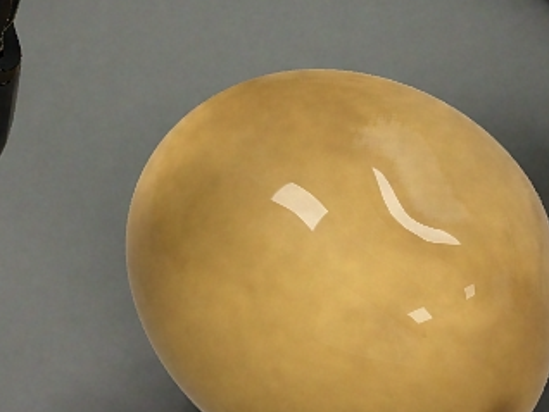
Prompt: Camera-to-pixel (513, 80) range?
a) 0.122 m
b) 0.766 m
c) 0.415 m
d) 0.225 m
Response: b)

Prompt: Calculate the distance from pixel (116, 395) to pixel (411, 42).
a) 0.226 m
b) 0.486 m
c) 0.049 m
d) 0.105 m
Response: d)

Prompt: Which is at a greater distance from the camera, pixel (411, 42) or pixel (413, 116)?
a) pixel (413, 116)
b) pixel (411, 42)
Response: b)

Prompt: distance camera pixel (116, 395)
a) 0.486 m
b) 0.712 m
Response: b)

